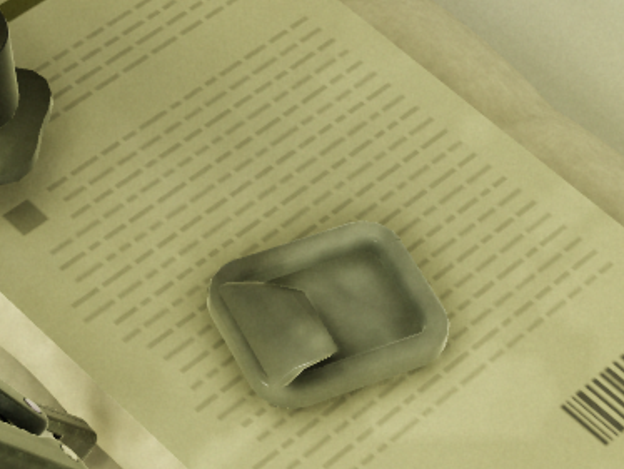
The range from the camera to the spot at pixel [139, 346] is 55.3 cm.
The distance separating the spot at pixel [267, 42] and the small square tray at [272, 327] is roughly 10.7 cm.
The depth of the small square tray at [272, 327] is 54.1 cm.
